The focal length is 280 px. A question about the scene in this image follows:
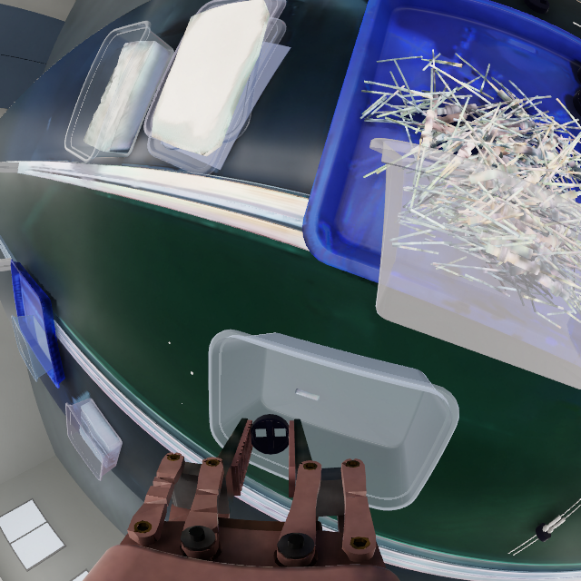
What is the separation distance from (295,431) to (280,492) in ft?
0.77

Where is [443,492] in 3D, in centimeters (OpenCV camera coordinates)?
(16.0, 21.2, 21.4)

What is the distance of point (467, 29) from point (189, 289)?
1.235ft

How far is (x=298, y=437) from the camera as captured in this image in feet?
0.47

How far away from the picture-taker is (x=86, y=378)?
0.47 meters

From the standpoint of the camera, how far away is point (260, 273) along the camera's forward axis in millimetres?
257

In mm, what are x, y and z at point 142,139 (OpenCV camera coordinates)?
(-187, -192, 291)

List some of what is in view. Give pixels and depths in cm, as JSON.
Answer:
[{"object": "black end cap", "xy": [260, 444], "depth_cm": 16.4}, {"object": "clear tub", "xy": [517, 303], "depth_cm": 8.8}]

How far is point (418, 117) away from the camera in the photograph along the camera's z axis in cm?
16.7

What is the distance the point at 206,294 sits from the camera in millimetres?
289

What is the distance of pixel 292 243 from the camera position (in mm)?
229

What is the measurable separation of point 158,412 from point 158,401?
0.02 m

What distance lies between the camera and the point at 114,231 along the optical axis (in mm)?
346

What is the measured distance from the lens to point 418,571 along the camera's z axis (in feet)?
0.73

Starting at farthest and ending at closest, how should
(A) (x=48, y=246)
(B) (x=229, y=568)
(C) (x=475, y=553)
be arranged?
1. (A) (x=48, y=246)
2. (C) (x=475, y=553)
3. (B) (x=229, y=568)

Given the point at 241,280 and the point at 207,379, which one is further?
the point at 207,379

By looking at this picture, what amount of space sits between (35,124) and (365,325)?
100.7 cm

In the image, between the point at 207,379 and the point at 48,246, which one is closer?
the point at 207,379
